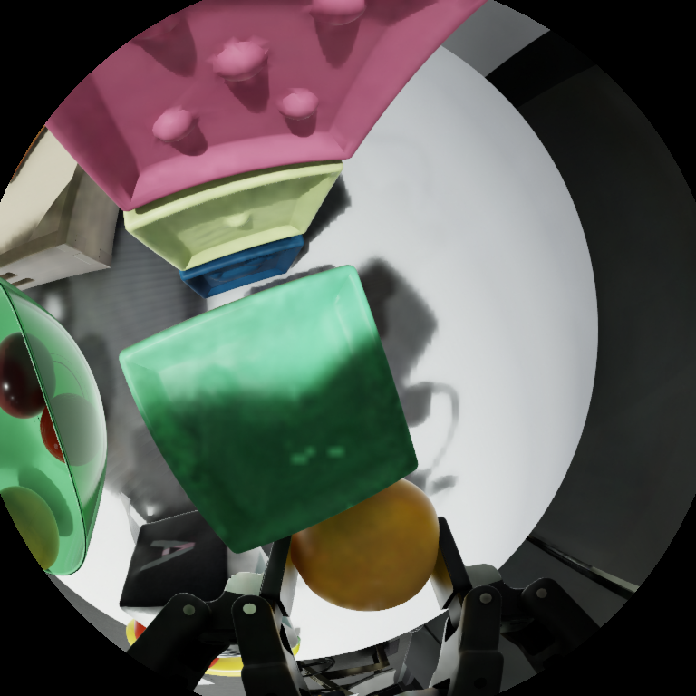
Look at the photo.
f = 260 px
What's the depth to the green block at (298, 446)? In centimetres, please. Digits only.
5.2
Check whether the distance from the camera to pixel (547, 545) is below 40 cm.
no
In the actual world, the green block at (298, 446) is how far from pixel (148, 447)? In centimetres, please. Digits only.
14.3
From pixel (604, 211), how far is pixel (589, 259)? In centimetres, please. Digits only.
20.6
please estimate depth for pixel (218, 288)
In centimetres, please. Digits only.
13.3
